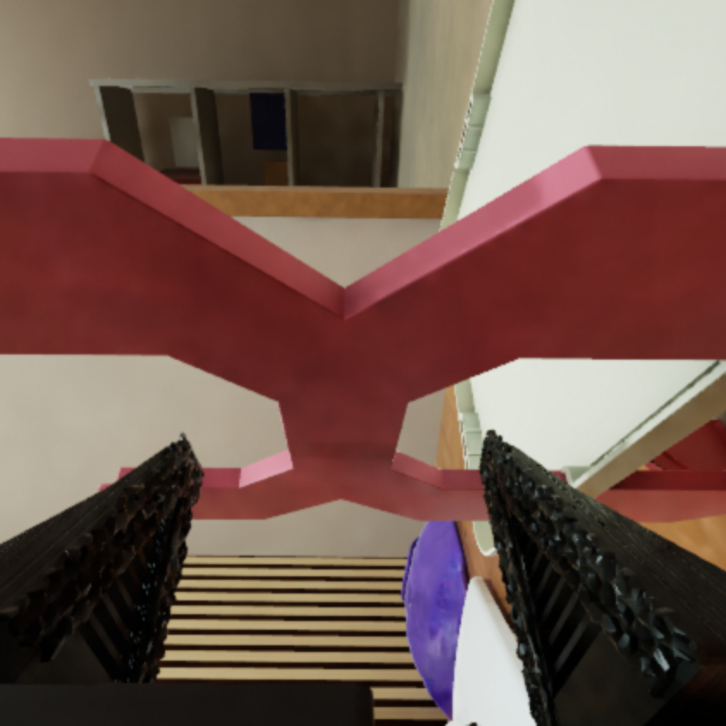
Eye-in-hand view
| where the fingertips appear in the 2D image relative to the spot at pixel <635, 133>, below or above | below |
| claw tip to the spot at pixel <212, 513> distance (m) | 0.084 |
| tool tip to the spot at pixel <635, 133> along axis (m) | 0.069 |
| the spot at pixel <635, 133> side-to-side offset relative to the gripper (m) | right: 0.094 |
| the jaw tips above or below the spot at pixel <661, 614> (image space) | above |
